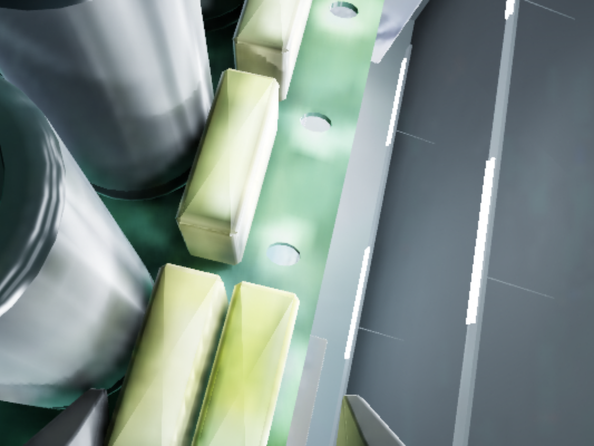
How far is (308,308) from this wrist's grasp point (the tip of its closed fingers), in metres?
0.029

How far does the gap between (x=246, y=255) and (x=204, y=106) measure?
0.106 feet

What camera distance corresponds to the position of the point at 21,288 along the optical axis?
60mm

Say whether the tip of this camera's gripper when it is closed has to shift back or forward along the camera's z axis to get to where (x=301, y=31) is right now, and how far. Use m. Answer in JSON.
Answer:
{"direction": "forward", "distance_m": 0.033}

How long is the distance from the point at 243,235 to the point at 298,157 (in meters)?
0.026

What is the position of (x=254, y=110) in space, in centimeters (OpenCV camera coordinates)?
(-0.8, -2.2, 11.6)

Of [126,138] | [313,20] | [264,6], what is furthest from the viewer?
[313,20]

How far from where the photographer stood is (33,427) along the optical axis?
114 millimetres

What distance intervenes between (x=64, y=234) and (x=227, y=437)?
0.047 metres

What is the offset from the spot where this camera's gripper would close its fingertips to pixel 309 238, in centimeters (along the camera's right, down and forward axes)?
(1.5, -3.2, 2.2)

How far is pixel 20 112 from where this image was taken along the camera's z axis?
64 millimetres

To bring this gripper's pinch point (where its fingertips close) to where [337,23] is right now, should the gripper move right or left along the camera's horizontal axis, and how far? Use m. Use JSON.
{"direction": "right", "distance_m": 0.023}

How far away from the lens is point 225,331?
10.2 cm

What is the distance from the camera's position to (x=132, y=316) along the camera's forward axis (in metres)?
0.098

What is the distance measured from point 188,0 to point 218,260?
0.176ft

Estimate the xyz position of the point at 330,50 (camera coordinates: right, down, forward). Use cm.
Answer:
(0.8, -4.2, 14.6)

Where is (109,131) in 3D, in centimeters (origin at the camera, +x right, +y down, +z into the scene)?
(-3.2, -1.5, 10.1)

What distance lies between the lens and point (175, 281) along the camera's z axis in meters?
0.104

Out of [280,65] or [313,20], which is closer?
[280,65]

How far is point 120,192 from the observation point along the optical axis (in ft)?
0.415

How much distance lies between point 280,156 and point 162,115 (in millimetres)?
38

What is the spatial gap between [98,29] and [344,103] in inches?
2.89

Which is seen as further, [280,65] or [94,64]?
[280,65]

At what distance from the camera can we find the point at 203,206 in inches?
4.29

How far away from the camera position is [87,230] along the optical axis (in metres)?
0.072

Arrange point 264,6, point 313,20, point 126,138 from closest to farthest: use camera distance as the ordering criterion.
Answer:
point 126,138 < point 264,6 < point 313,20
